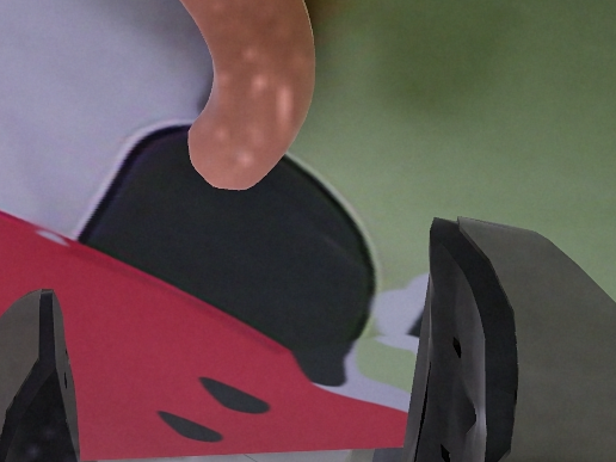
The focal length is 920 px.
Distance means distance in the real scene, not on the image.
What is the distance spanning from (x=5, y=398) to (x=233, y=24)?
0.072 meters

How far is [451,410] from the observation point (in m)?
0.103

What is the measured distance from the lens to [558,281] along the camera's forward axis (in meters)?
0.088

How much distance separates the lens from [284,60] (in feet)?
0.509

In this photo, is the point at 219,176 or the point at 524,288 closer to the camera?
the point at 524,288

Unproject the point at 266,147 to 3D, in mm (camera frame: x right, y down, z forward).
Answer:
(-8, -16, 176)

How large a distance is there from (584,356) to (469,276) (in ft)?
0.043

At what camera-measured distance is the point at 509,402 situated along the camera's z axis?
0.080 meters

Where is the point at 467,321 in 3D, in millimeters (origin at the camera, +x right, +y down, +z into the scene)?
(16, 9, 91)

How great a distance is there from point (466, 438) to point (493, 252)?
22 mm

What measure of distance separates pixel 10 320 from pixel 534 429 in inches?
2.46

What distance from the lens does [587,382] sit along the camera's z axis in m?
0.080

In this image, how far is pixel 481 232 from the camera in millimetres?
94

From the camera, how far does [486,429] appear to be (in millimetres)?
81

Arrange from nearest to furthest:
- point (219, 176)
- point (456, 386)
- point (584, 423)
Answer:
point (584, 423) < point (456, 386) < point (219, 176)

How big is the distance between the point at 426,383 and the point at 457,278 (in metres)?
0.022

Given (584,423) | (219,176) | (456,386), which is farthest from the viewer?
(219,176)

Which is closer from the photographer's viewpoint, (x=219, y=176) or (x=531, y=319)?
(x=531, y=319)

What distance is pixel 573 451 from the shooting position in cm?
8.0

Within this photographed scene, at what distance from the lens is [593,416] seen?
79 millimetres

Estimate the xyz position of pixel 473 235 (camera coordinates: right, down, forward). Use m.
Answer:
(0.017, 0.000, 0.093)
